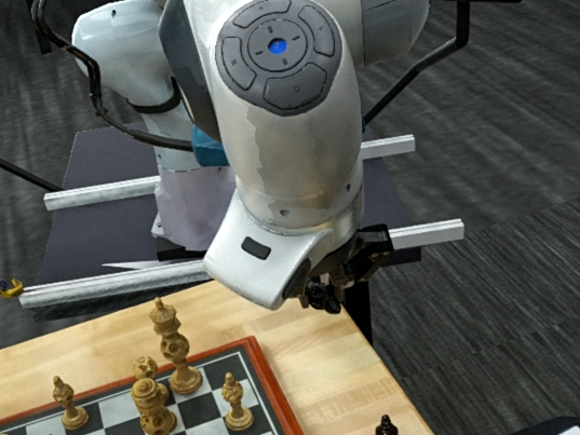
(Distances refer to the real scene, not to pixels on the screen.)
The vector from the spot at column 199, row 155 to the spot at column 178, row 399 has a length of 309 millimetres.
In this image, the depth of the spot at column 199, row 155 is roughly 599 millimetres.
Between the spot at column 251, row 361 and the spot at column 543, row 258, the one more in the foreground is the spot at column 251, row 361.
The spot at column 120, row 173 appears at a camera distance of 1537 millimetres.
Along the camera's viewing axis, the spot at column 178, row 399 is 784 millimetres out.
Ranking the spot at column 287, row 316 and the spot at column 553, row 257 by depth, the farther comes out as the spot at column 553, row 257.
